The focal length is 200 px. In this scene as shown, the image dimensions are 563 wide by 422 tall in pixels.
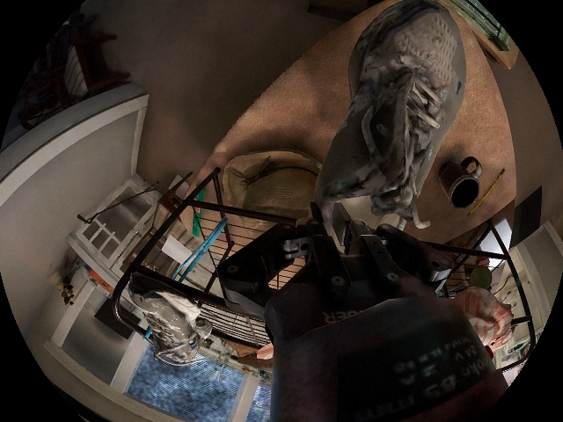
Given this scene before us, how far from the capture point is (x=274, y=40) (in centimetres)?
79.7

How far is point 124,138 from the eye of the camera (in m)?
1.232

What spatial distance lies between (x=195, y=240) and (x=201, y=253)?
46.98 inches

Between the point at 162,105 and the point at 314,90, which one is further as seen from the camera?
the point at 162,105

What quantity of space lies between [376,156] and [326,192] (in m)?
0.042

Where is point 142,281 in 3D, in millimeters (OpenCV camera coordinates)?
(-164, 83, 182)

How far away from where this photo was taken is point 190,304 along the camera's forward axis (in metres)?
0.223

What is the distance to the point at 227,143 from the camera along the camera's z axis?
1.436 ft

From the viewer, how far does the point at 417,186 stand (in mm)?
127

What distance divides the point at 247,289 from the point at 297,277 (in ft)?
0.076

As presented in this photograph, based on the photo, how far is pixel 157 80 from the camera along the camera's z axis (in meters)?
1.059

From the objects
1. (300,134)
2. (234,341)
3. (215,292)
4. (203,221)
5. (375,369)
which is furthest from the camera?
(215,292)

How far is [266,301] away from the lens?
7.9 centimetres

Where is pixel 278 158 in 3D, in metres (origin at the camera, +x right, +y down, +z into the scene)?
(-0.007, -0.114, 0.422)

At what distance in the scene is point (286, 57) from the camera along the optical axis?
2.807 ft

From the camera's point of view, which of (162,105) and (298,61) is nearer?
(298,61)

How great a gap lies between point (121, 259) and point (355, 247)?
6.337 ft
